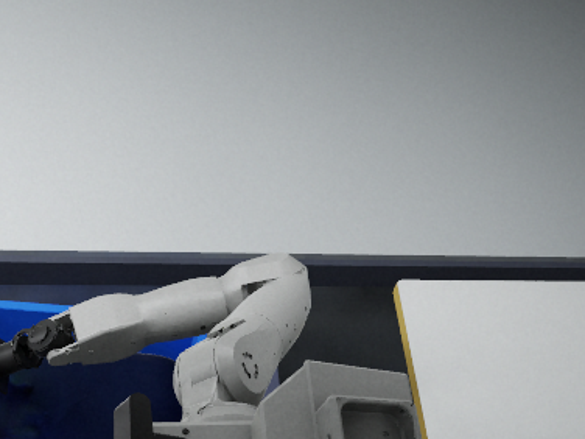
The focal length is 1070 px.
Which of point (279, 42) or point (143, 206) is the shorter distance from the camera? -> Point (143, 206), it seems.
how far away is point (161, 119) from point (515, 170)
Measure in feet. -> ~2.9 feet
Along the viewing direction, how far away is point (161, 119) (feet)? -> About 8.4 feet from the camera.
How far does point (462, 214) lie from the point of view of this shot (feet)? -> The depth is 8.5 feet.
Point (279, 42) to point (143, 206), how far (feet)? -> About 2.1 feet apart.
how far away is point (203, 167) from the camera in this shot
Measure in feet. -> Approximately 8.2 feet.
